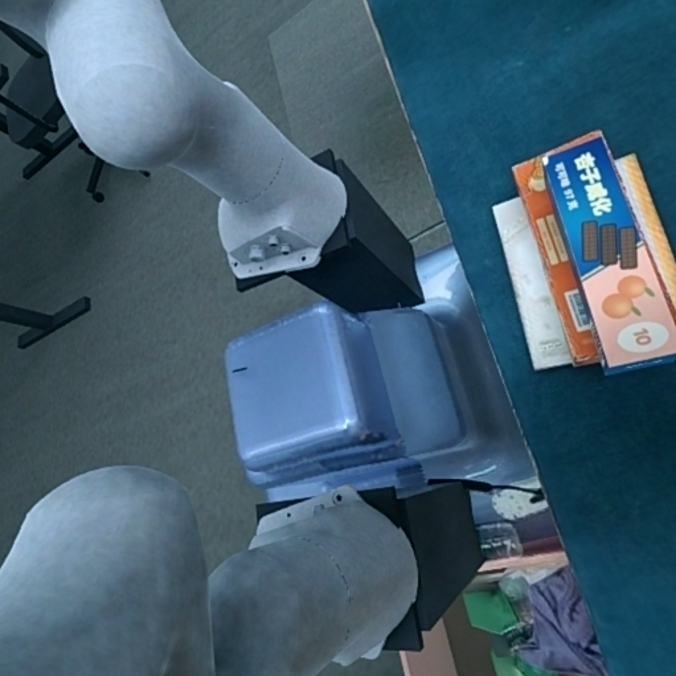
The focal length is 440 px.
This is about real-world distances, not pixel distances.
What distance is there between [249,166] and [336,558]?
424mm

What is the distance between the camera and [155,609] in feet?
0.672

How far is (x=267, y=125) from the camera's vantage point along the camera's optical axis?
0.515 meters

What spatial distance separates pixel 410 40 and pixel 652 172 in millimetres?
396

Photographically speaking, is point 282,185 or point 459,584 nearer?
point 282,185

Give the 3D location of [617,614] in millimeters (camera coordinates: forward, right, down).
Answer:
(419, 257, 256)

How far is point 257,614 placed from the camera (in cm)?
31.8

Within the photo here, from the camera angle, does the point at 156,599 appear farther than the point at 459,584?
No

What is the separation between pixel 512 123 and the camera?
567 mm

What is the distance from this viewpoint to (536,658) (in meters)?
0.860

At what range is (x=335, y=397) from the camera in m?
0.567

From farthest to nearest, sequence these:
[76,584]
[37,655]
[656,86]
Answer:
1. [656,86]
2. [76,584]
3. [37,655]

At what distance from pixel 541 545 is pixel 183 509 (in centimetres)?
89.1

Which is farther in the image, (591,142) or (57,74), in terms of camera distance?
(591,142)

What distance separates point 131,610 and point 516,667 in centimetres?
101.1

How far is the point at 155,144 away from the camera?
35.3cm

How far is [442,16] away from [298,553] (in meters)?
0.730

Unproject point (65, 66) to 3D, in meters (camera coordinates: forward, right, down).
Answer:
(0.324, -0.206, -0.204)

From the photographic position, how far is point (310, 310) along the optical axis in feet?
2.019

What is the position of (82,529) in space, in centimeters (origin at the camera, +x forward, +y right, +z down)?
(22.0, -13.2, 9.9)

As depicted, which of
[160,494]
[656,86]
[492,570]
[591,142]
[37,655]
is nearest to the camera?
[37,655]

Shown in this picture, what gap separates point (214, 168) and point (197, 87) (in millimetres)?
106

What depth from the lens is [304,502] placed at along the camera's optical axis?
571 mm
